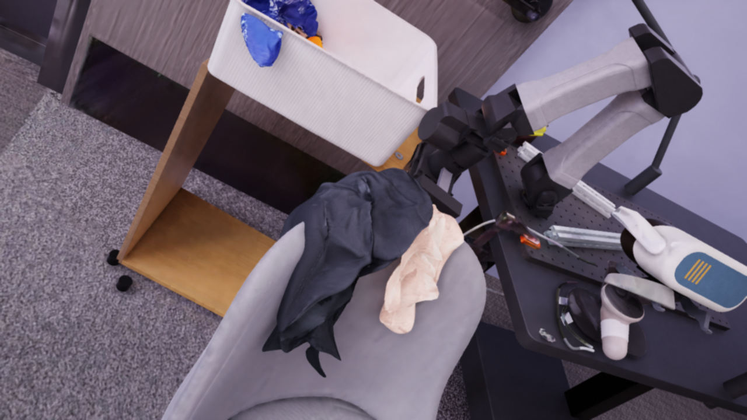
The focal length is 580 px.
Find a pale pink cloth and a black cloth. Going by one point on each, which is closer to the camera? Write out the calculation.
Pale pink cloth: at (446, 233), depth ~ 80.4 cm
Black cloth: at (367, 230), depth ~ 70.8 cm
Comparison: 70.8 < 80.4
Answer: black cloth
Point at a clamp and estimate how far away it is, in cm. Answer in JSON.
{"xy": [479, 248], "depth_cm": 99.1}
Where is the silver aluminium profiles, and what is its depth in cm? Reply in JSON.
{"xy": [597, 237], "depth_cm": 108.8}
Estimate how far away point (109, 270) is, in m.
1.41
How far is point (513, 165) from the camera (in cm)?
113.2
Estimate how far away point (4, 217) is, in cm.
134.2
